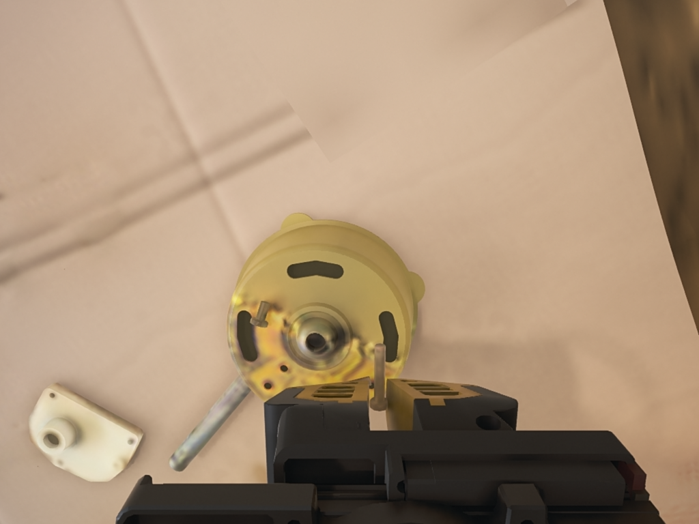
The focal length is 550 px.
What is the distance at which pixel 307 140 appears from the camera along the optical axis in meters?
0.23

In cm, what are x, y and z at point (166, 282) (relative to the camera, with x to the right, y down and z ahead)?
(-8.3, 0.9, 25.0)

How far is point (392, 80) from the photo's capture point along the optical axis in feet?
0.73

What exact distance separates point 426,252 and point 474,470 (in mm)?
144

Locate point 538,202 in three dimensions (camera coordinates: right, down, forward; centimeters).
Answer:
(8.0, -2.5, 23.2)

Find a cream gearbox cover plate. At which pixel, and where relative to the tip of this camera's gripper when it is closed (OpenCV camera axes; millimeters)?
[65,430], offset (-144, 30, 61)

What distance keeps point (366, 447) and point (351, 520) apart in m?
0.01

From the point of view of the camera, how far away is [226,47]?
0.23m

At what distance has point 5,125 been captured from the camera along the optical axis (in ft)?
0.78

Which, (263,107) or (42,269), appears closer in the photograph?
(263,107)

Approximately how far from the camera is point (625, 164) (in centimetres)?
22.6

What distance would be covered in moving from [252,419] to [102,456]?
7.6cm

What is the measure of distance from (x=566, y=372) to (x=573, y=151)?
0.325 ft

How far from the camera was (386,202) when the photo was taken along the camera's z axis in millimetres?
236

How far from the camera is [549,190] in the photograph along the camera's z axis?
230 millimetres

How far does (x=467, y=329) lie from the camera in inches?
9.72

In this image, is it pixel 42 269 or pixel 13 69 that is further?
pixel 42 269

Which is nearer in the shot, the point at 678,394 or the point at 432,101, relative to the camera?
the point at 432,101
